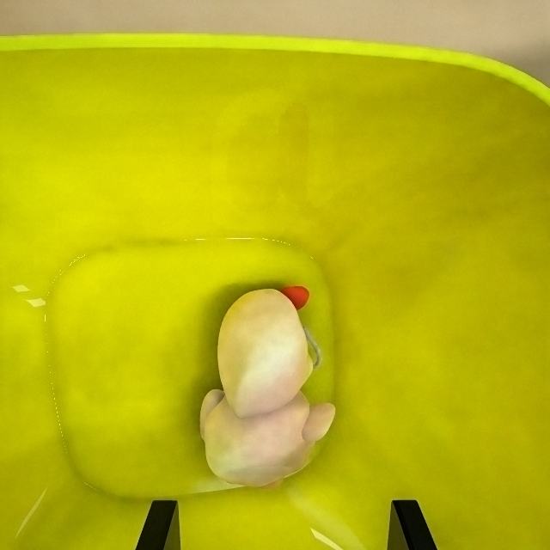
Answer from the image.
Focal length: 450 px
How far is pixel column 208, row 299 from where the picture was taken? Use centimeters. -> ~16.7 cm
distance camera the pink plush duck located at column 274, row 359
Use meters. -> ~0.138 m
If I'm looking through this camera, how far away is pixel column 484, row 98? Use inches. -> ~3.6 in
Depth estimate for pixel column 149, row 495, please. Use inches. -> ~7.2 in
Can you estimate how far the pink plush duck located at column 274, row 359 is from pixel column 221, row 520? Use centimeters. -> ~8.7 cm
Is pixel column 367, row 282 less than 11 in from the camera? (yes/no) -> Yes
